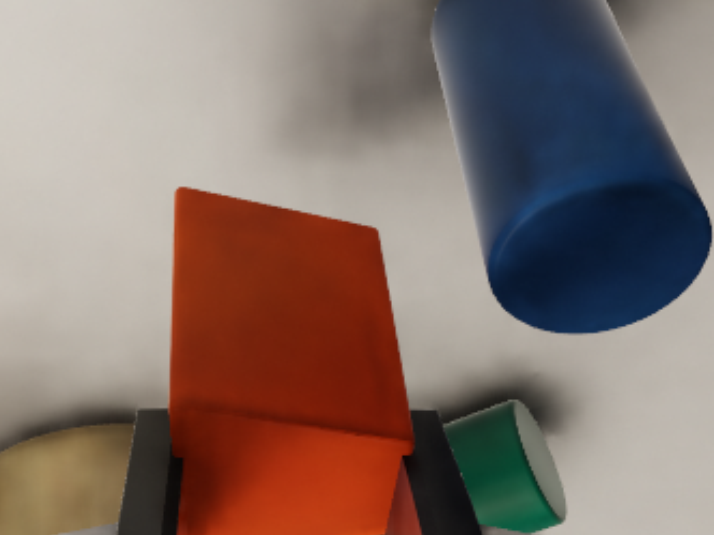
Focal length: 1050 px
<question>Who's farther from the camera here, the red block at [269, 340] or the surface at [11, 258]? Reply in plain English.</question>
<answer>Of the red block at [269, 340] and the surface at [11, 258], the more distant from the viewpoint is the surface at [11, 258].</answer>
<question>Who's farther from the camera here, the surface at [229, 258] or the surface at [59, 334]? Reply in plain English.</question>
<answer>Of the surface at [229, 258] and the surface at [59, 334], the more distant from the viewpoint is the surface at [59, 334].</answer>
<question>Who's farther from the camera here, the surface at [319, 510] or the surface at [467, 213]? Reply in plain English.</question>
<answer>Of the surface at [319, 510] and the surface at [467, 213], the more distant from the viewpoint is the surface at [467, 213].</answer>
